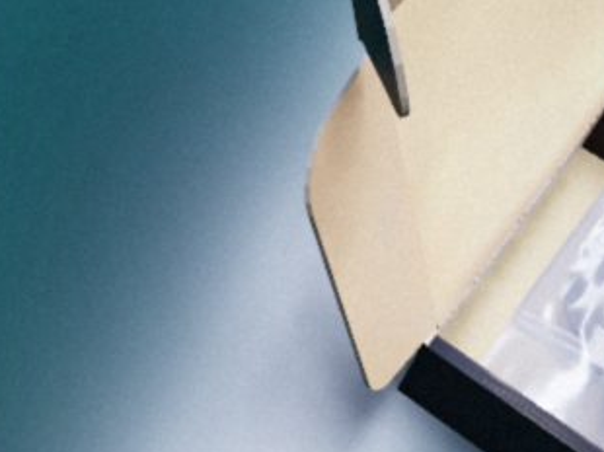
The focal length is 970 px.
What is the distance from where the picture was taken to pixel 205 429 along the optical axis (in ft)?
0.854

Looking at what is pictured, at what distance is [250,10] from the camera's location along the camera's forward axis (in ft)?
1.083

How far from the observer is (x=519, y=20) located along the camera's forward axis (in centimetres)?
21.8

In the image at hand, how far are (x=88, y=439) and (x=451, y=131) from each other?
4.99 inches

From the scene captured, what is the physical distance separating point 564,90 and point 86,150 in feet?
0.464

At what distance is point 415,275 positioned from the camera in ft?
0.720

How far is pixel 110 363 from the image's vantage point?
0.266m

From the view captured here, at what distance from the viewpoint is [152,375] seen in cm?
26.6

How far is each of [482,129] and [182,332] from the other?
0.104 meters

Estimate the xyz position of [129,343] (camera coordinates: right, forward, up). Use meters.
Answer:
(-0.049, 0.270, -0.033)

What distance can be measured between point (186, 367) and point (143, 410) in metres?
0.017

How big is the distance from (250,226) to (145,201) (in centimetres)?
3.3

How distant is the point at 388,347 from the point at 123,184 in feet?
0.372

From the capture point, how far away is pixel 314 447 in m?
0.261

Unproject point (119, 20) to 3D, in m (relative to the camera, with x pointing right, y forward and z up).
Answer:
(-0.062, 0.323, 0.069)

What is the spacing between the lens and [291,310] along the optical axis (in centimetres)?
27.9

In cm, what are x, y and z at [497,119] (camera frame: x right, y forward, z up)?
(4.5, 22.6, 2.4)

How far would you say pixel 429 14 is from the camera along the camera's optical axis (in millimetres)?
187
